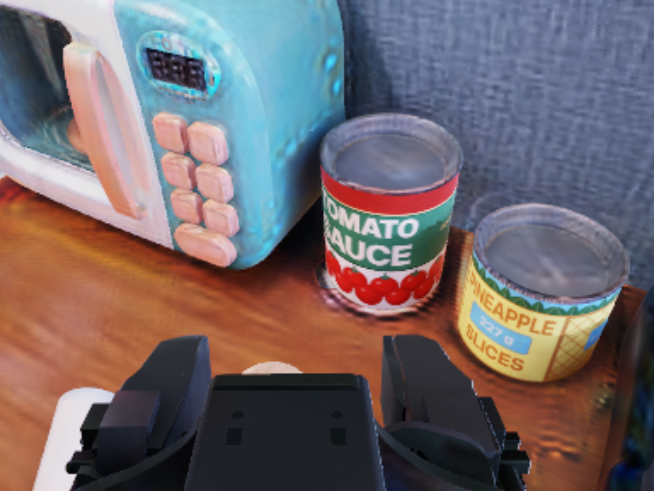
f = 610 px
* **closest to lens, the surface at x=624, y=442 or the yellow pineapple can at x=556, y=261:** the surface at x=624, y=442
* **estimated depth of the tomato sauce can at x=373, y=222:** 289 mm
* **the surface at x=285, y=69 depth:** 276 mm
